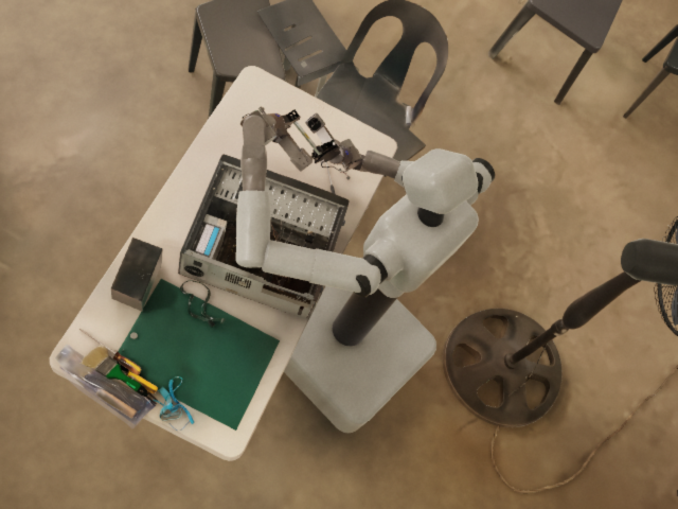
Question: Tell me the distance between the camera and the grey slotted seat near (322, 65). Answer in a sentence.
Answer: The z-distance from the camera to the grey slotted seat near (322, 65) is 10.6ft.

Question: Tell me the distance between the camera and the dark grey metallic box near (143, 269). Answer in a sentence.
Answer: The z-distance from the camera to the dark grey metallic box near (143, 269) is 7.5ft.

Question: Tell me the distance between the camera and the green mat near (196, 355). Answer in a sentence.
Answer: The z-distance from the camera to the green mat near (196, 355) is 7.7ft.

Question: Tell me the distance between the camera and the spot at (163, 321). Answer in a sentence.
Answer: The z-distance from the camera to the spot at (163, 321) is 7.7ft.

